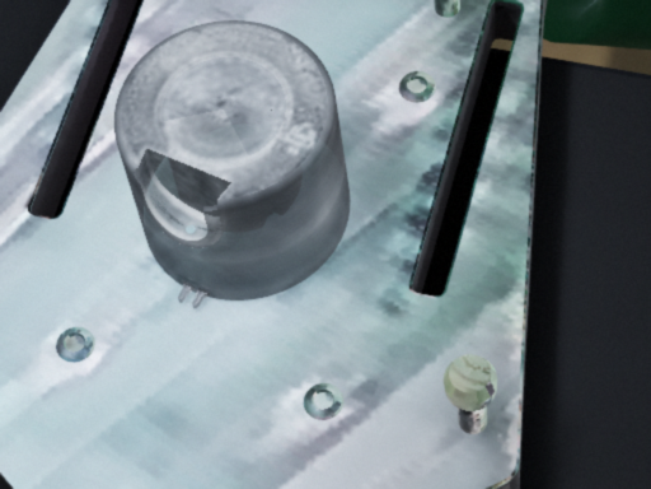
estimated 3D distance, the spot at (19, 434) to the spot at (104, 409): 0.9 inches
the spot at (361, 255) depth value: 22.0 inches
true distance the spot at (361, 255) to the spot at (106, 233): 2.9 inches
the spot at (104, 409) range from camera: 21.3 inches
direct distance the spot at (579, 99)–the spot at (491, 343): 3.8 inches
